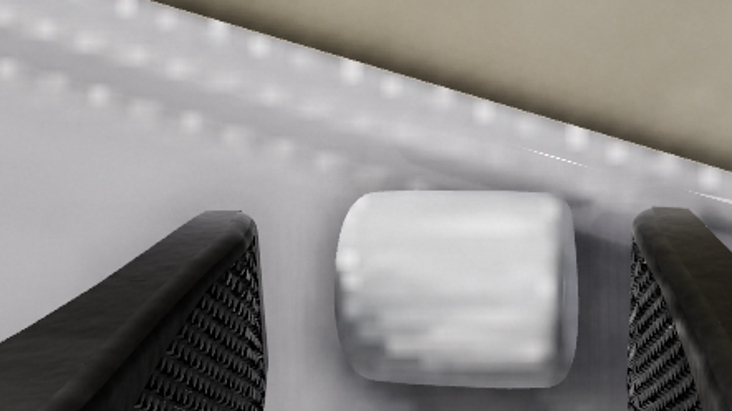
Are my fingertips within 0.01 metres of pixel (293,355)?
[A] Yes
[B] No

B

